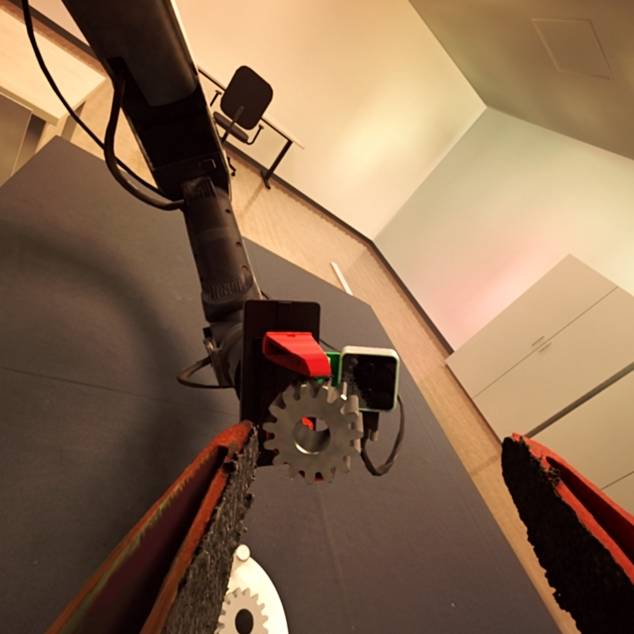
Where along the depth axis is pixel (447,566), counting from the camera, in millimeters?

That's 509 mm.

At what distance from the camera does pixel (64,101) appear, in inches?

Its depth is about 15.3 in.

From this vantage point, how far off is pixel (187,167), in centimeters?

Maybe 40.4 cm.

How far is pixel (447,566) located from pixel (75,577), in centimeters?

46.7 cm

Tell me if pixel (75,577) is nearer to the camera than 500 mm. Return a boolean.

true

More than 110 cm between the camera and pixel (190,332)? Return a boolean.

false

